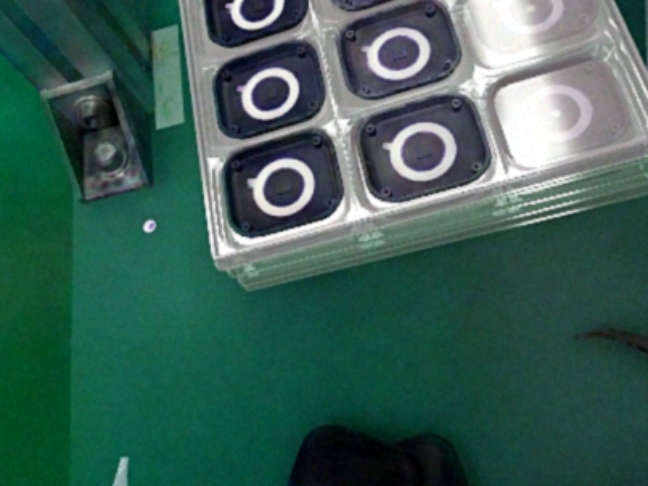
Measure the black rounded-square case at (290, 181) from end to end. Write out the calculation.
Real span ~ 4.4 cm
Edges: (225, 199), (339, 168)
Span in pixels = sqrt((339 - 225)**2 + (199 - 168)**2) = 118 px
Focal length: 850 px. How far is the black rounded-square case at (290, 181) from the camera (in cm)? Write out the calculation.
Distance = focal length * real span / span in pixels = 850 * 4.4 / 118 = 31.7 cm
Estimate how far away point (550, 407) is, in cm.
29.2
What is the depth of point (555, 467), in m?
0.284
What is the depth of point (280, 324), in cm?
33.7
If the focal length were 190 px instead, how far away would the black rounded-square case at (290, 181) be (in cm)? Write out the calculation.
Distance = focal length * real span / span in pixels = 190 * 4.4 / 118 = 7.1 cm
